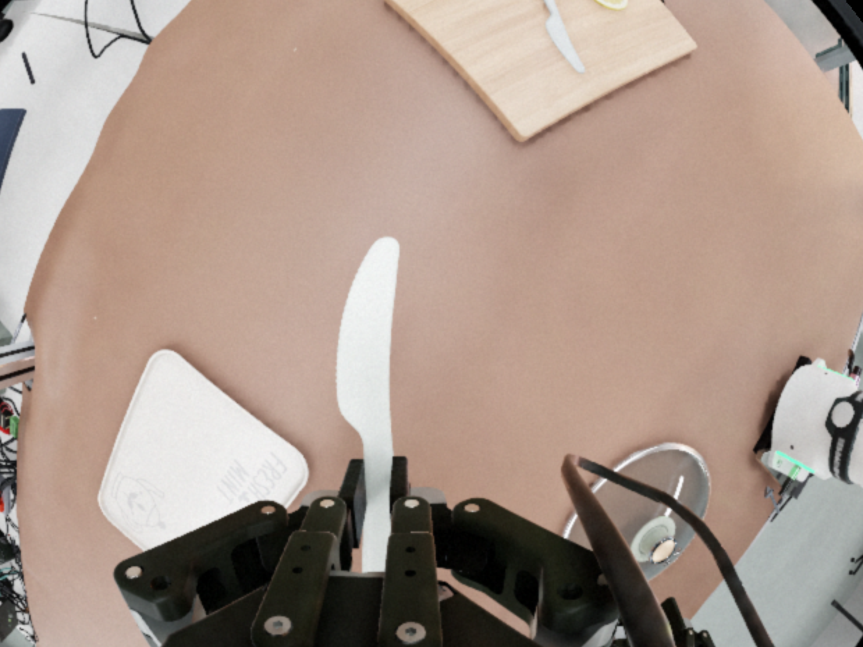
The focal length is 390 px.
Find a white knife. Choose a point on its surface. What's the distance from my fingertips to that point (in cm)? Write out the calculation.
Where the fingertips would meet: pixel (379, 478), depth ≈ 16.0 cm
White knife: pixel (362, 312), depth ≈ 14.9 cm
Forward = object depth - fingertip depth = 14.9 - 16.0 = -1.1 cm
Right of the fingertips ≈ -0.5 cm
Down from the fingertips ≈ -7.0 cm
Distance = √(forward² + right² + down²) = √((-1.1)² + (-0.5)² + (-7.0)²) = 7.1 cm
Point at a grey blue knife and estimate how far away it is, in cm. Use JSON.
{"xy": [554, 32], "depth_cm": 29.0}
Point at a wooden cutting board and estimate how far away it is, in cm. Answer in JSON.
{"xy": [501, 28], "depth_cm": 29.4}
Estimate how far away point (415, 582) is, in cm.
7.2
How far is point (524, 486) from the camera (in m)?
0.401
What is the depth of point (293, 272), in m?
0.356
